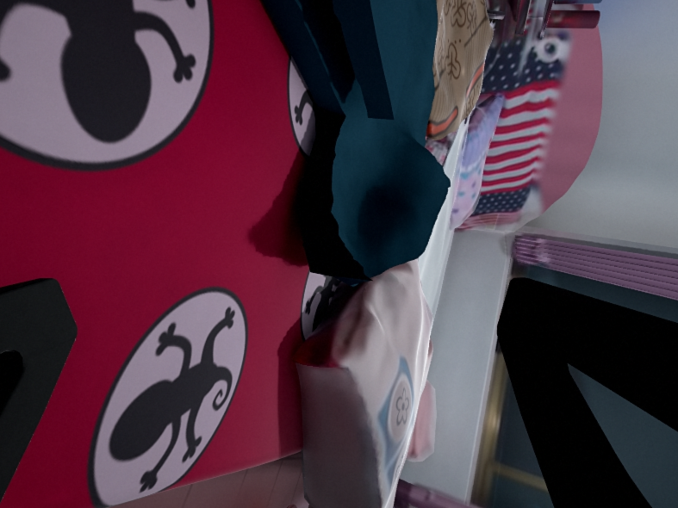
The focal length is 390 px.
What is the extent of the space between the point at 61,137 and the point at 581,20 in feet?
6.12

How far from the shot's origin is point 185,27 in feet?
0.57

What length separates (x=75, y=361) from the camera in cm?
15.0

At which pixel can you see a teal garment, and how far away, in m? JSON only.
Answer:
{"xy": [390, 188], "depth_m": 0.405}

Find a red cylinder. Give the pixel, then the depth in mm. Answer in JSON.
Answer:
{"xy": [558, 20], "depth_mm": 1515}

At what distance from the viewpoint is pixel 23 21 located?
11.5 centimetres

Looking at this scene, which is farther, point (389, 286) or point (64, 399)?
point (389, 286)

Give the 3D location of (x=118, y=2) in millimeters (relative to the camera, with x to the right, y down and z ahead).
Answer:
(-80, -91, 142)

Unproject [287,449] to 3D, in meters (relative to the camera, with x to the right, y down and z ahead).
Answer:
(-0.052, 0.196, 0.387)

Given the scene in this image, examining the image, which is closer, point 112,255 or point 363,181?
point 112,255

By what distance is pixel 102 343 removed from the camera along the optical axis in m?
0.16

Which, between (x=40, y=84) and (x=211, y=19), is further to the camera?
(x=211, y=19)

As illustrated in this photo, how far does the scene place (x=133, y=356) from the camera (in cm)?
17.9

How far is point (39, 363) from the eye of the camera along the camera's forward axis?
0.229ft

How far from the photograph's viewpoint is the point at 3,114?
0.11 m

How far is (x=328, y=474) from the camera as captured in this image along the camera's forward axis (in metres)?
0.42

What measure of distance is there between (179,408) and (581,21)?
186.2 centimetres

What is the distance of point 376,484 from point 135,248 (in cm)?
35.0

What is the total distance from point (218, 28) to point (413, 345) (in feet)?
1.18
